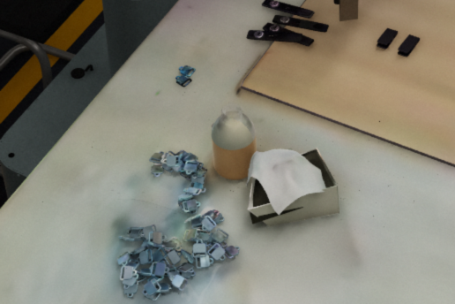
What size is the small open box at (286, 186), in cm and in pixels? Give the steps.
Physical size ≈ 12.5 cm
Endpoints: (250, 189), (335, 183)
Size in the image = sqrt((335 - 250)^2 + (189 - 183)^2) = 85 px
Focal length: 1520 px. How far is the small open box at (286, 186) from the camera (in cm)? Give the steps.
Depth = focal length * physical size / size in the image = 1520 * 12.5 / 85 = 223.5 cm
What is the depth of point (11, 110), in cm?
346.1
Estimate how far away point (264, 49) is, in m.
2.482
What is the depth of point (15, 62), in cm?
358.0
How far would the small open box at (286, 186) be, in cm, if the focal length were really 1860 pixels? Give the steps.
Depth = focal length * physical size / size in the image = 1860 * 12.5 / 85 = 273.5 cm
